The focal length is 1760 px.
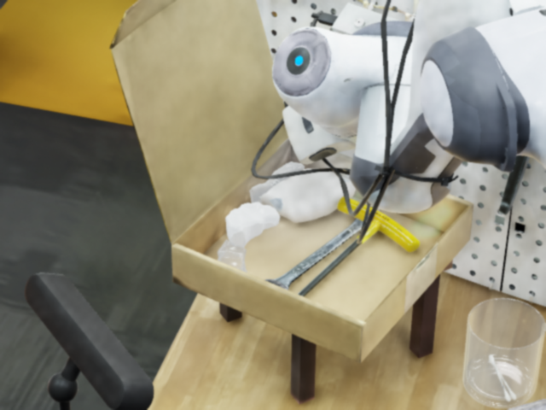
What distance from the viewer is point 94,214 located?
3.44 meters

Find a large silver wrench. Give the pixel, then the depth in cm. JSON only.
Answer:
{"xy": [294, 272], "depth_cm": 189.8}

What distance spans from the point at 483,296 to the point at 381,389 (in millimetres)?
209

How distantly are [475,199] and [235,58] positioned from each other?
13.61 inches

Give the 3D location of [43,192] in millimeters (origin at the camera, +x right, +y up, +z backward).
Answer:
(-456, 25, -3496)

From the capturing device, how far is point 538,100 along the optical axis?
1.30 meters

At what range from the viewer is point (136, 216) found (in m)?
3.44

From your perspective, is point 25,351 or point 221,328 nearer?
point 221,328

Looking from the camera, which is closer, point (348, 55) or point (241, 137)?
point (348, 55)

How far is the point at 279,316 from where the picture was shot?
1829 millimetres

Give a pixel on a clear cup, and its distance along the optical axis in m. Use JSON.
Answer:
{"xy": [502, 336], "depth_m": 1.999}

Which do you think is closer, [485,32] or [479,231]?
[485,32]

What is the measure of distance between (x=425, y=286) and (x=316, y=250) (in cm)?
12.8

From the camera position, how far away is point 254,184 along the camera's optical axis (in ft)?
6.51

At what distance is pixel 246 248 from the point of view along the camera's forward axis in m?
1.94

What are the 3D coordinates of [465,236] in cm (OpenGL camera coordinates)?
(21.2, -3.4, -194.3)

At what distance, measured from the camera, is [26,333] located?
3.16 meters

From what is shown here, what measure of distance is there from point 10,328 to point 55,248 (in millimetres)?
236

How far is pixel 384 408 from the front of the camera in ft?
6.43

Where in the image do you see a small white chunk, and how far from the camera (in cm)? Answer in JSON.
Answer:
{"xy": [240, 218], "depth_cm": 193.5}
